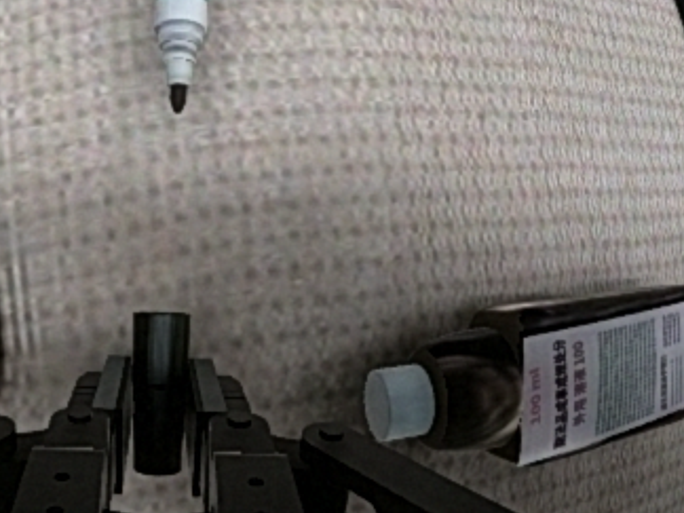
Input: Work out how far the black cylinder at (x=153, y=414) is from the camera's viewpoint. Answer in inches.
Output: Roughly 5.3 inches from the viewpoint.
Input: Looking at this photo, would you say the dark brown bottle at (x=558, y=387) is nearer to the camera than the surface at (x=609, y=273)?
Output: Yes.
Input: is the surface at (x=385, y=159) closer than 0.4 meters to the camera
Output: Yes.
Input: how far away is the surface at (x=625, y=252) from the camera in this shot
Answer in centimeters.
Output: The surface at (x=625, y=252) sits about 25.2 centimeters away.
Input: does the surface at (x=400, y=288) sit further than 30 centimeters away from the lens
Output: No.
